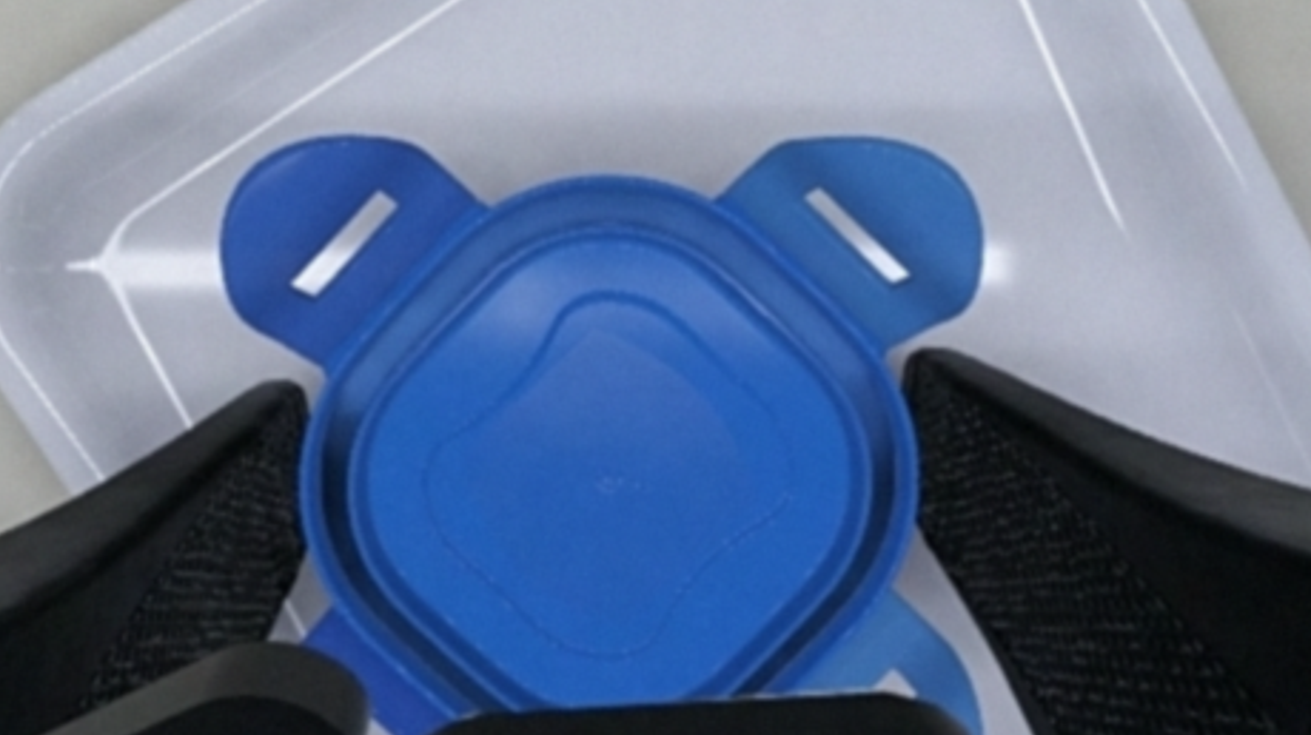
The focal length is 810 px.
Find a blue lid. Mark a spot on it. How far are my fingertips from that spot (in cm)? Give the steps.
Where the fingertips would meet: at (606, 421), depth ≈ 12.1 cm
Blue lid: at (665, 511), depth ≈ 12.0 cm
Forward = object depth - fingertip depth = 12.0 - 12.1 = -0.1 cm
Right of the fingertips ≈ 0.9 cm
Down from the fingertips ≈ 1.4 cm
Total distance = sqrt(forward^2 + right^2 + down^2) = sqrt((-0.1)^2 + 0.9^2 + 1.4^2) = 1.7 cm
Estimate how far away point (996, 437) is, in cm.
9.5
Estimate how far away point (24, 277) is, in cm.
13.2
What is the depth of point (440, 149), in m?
0.137
